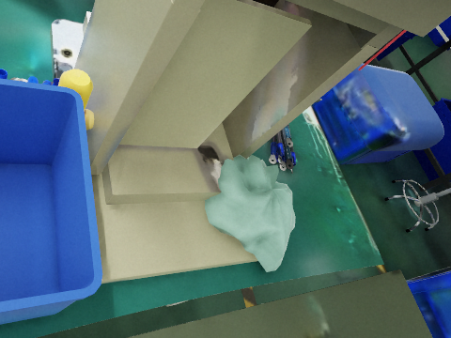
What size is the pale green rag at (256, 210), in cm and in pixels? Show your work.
Physical size: about 11.8 cm
Edge pixels: (219, 193), (293, 228)
Apparent size = sqrt((293 - 219)^2 + (228 - 193)^2) = 82 px
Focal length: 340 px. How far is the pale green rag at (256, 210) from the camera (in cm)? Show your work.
Depth = focal length * physical size / apparent size = 340 * 11.8 / 82 = 48.9 cm
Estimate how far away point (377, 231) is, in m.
1.973
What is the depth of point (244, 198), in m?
0.437
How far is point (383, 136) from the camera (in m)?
1.842
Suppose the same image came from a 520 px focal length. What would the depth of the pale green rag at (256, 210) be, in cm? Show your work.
Depth = focal length * physical size / apparent size = 520 * 11.8 / 82 = 74.8 cm
